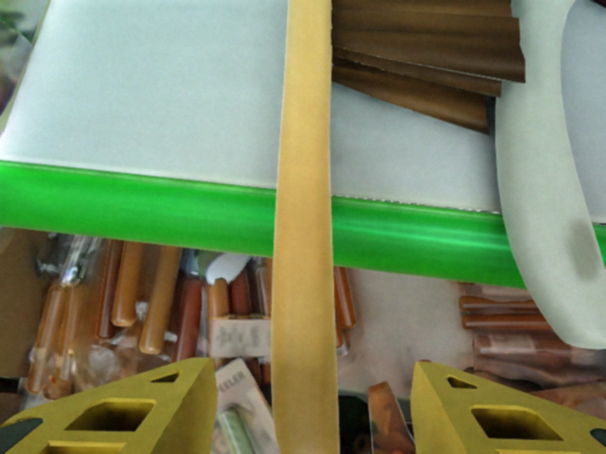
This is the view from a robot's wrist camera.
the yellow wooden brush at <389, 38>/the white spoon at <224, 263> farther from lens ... the white spoon
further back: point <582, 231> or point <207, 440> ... point <582, 231>
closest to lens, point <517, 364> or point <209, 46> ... point <209, 46>
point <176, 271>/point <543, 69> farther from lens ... point <176, 271>
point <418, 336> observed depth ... 477 mm
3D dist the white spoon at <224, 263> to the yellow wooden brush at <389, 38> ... 349 mm
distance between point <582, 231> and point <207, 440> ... 122 mm
